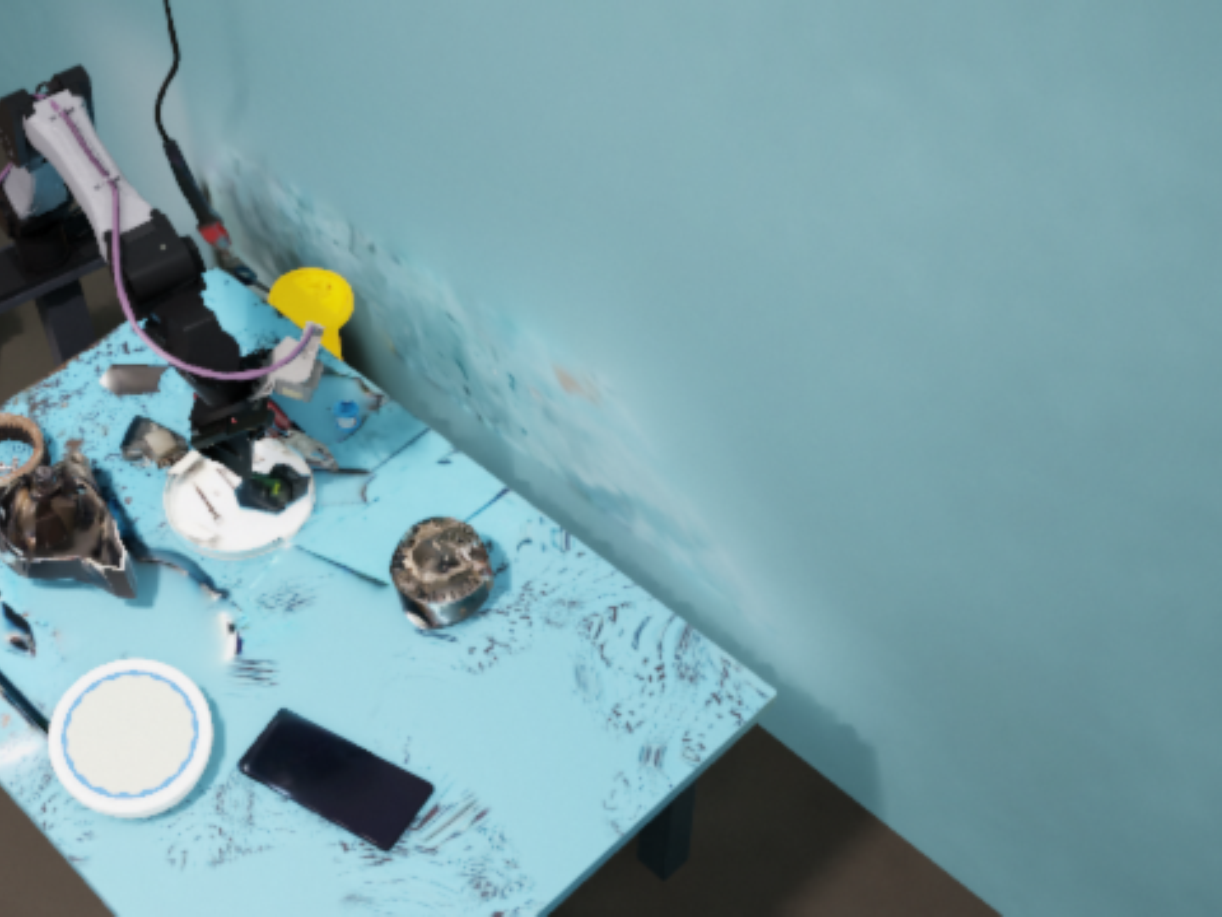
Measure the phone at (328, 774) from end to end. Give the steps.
Actual size ≈ 18.2 cm
Endpoints: (259, 736), (412, 820)
Size in the image = sqrt((412 - 259)^2 + (820 - 736)^2) = 175 px
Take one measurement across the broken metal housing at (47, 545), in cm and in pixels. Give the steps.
Actual size ≈ 12.2 cm
Endpoints: (5, 562), (114, 521)
Size in the image = sqrt((114 - 5)^2 + (562 - 521)^2) = 116 px
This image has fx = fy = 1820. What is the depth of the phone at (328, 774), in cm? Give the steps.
Depth = focal length * actual size / size in the image = 1820 * 18.2 / 175 = 189.3 cm
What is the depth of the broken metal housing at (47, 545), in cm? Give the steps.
Depth = focal length * actual size / size in the image = 1820 * 12.2 / 116 = 191.4 cm
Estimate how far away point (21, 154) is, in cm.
191.3
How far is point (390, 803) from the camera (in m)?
1.773
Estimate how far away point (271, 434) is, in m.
2.080
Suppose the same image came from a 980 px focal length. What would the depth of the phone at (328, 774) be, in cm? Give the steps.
Depth = focal length * actual size / size in the image = 980 * 18.2 / 175 = 101.9 cm
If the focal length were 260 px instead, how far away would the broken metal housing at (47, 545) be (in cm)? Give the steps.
Depth = focal length * actual size / size in the image = 260 * 12.2 / 116 = 27.3 cm
